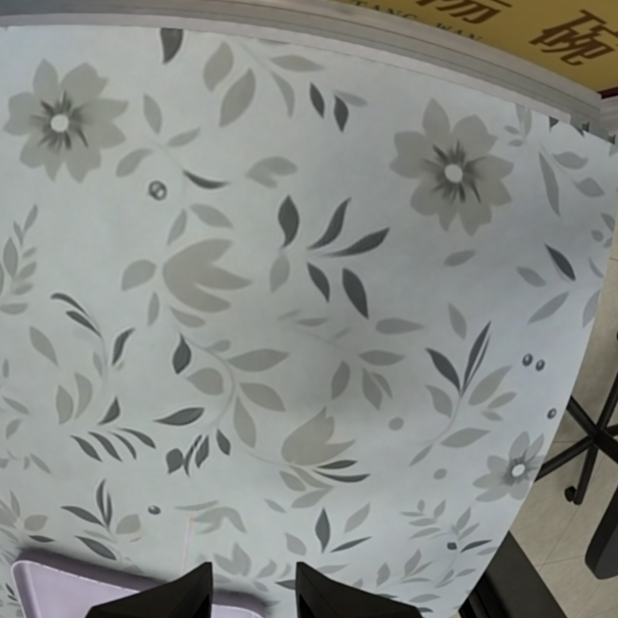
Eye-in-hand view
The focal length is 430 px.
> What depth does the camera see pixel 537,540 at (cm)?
The camera is 136 cm from pixel 537,540.
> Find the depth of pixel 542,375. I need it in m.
Somewhere near 0.27 m.
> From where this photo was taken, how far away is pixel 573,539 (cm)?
Depth: 141 cm.
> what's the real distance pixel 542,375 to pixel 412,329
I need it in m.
About 0.11 m, straight-line.
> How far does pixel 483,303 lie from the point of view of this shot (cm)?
Roughly 25 cm.
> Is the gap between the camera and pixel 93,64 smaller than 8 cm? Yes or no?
no
